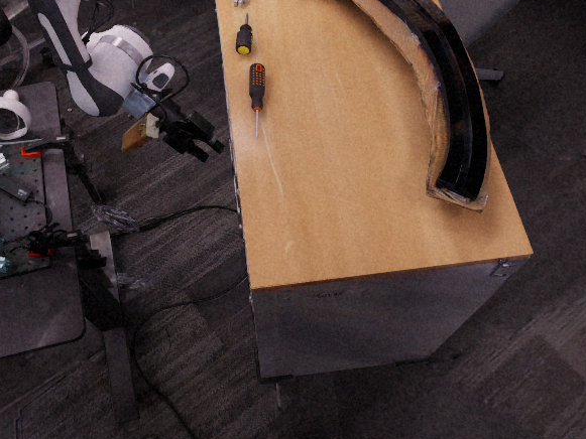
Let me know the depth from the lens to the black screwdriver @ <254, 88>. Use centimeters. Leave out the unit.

101.9

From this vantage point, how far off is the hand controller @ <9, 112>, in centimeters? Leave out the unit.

112.7

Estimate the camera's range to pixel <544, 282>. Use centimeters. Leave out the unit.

184.4

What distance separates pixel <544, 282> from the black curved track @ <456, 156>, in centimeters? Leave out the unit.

112.4

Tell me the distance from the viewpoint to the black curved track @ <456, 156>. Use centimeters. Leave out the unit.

91.0

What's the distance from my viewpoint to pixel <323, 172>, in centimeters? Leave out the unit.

97.3

